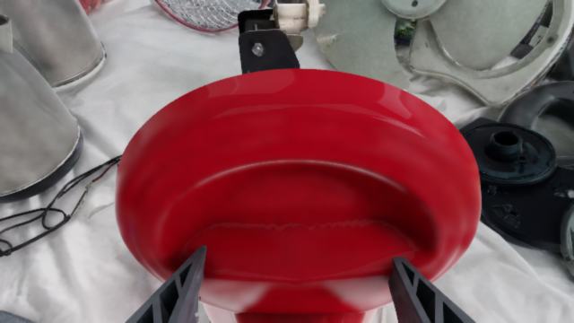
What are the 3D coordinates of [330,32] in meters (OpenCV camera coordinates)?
(0.079, -0.232, 0.620)

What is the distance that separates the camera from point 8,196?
436 millimetres

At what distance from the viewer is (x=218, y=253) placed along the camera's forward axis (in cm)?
11.5

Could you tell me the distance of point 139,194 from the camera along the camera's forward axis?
0.095m

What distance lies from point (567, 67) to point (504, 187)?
0.331 m

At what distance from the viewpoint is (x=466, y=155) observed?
9.2 centimetres

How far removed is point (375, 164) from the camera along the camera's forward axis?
0.083 meters

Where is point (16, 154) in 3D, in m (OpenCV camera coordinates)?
(-0.320, -0.008, 0.407)

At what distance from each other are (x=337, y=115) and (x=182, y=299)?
66mm

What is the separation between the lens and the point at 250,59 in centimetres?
43.3

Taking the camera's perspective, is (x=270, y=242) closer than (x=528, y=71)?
Yes

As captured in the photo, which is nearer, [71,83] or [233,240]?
[233,240]

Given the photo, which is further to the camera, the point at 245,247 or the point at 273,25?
the point at 273,25

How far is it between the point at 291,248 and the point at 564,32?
1.986ft

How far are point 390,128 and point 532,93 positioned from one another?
62.9 centimetres

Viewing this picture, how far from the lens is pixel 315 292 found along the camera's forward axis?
0.375 feet

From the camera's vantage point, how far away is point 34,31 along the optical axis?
1.691 feet
